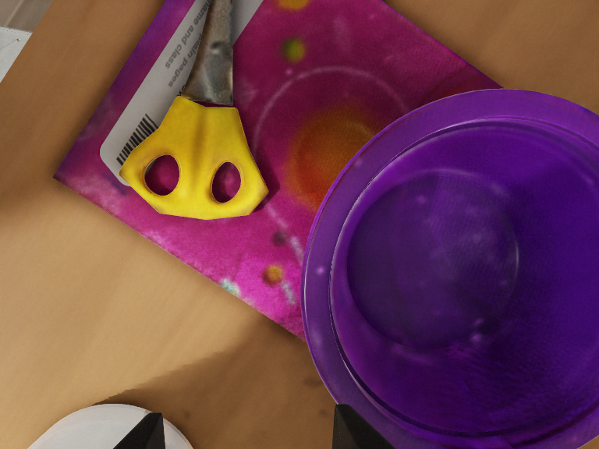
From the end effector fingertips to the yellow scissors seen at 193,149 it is one hundred sixty-five millimetres.
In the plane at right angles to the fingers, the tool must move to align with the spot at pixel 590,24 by one hundred eighty-three millimetres right and eighty-eight millimetres up.
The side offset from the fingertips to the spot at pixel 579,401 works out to one hundred forty-five millimetres right.
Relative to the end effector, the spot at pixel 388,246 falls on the right.
